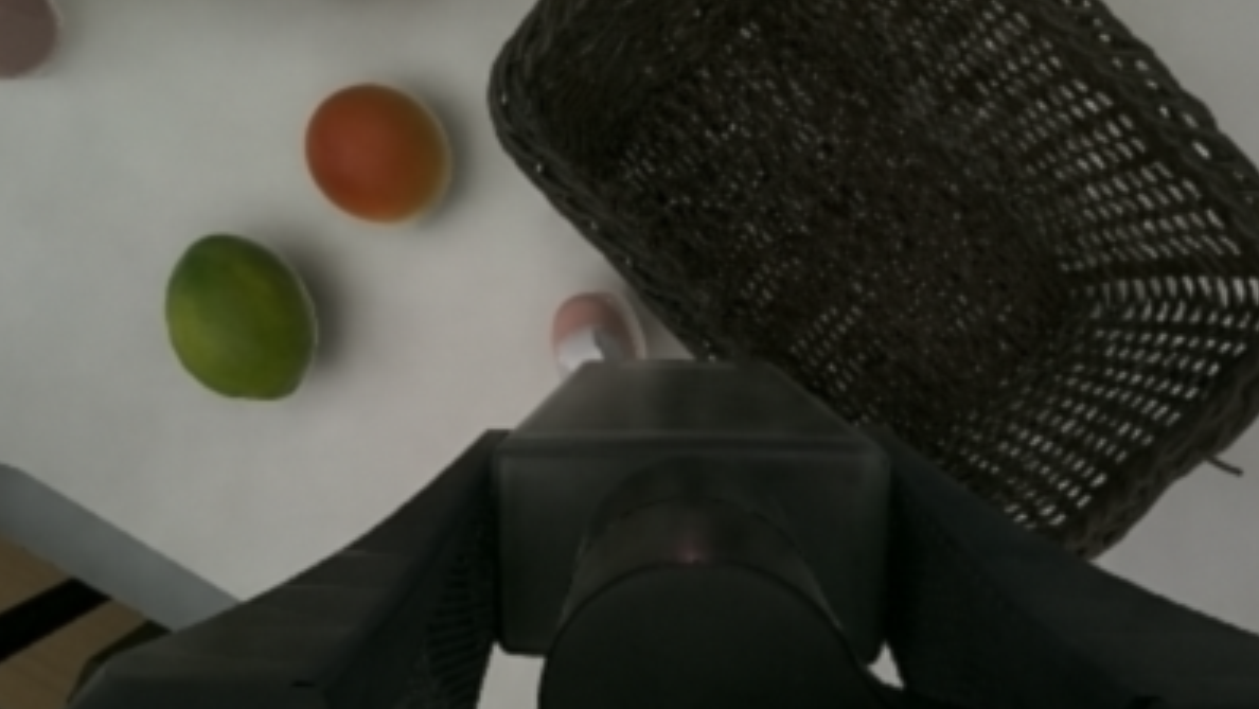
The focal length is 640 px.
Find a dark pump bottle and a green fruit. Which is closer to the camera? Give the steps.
Dark pump bottle: pixel (704, 538), depth ≈ 6.4 cm
Green fruit: pixel (265, 351), depth ≈ 29.8 cm
Compare the depths: 6.4 < 29.8
Closer: dark pump bottle
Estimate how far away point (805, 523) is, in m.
0.095
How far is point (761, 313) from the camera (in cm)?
32.4
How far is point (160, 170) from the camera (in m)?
0.352
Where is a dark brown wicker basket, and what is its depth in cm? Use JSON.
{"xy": [586, 39], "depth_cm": 26.4}
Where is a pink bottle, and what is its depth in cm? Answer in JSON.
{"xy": [567, 316], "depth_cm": 25.4}
